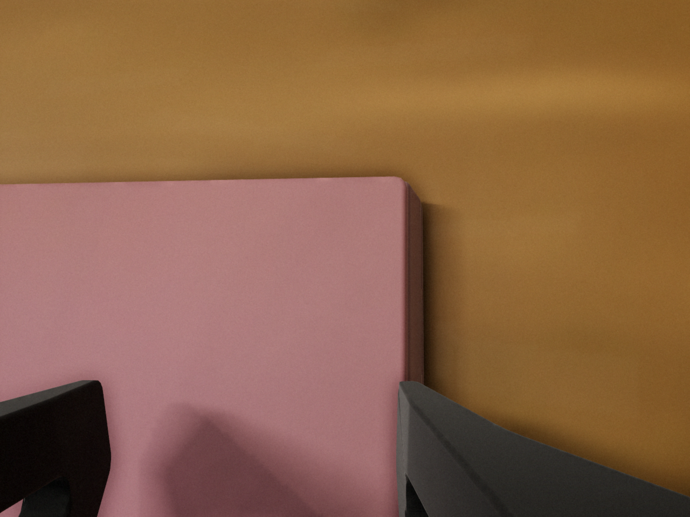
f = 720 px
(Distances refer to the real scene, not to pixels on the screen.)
point-to-point distance point (x=3, y=429)–point (x=12, y=215):
66 mm
foreground pick, point (x=3, y=429) vs point (x=350, y=236):
point (x=3, y=429)
estimated depth of point (x=310, y=329):
115 mm
point (x=388, y=225) distance to camera:
119 mm
est. distance point (x=310, y=329) to point (x=658, y=439):
59 mm
point (x=388, y=225) to point (x=350, y=236) straight line:
7 mm
point (x=658, y=439) distance to camera:
115 mm
